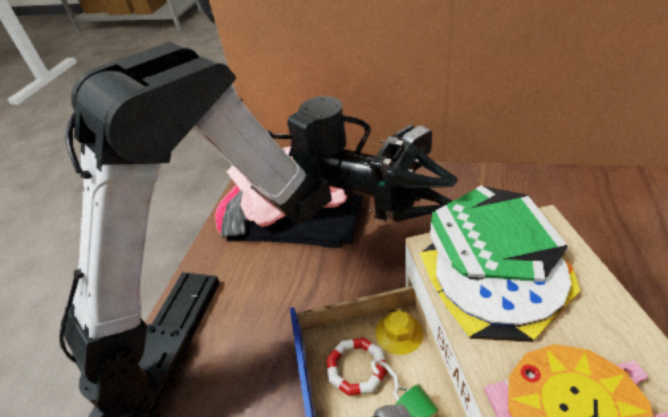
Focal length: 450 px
Work out how much farther the rain hat at x=406, y=334 lies from the camera than the weather disc at x=469, y=290 does. -> 9.6cm
What depth does the camera see the surface at x=20, y=340 at? -> 159.6cm
Now determine: the surface at x=448, y=266 or the surface at x=236, y=387, which is farther from the camera? -> the surface at x=236, y=387
What is the depth value of the pullover at x=492, y=225? -> 54.1cm
From the rain hat at x=406, y=334, how far is the pullover at x=492, y=225? -> 17.5cm
If you measured straight from the swim ring at x=355, y=389 to the weather disc at x=469, y=290 with a ruler, what would you get? -> 18.7cm
What's the depth to the swim ring at x=355, y=389? -> 54.7cm
depth check: the surface at x=281, y=367 beyond the surface at x=610, y=143? -> no
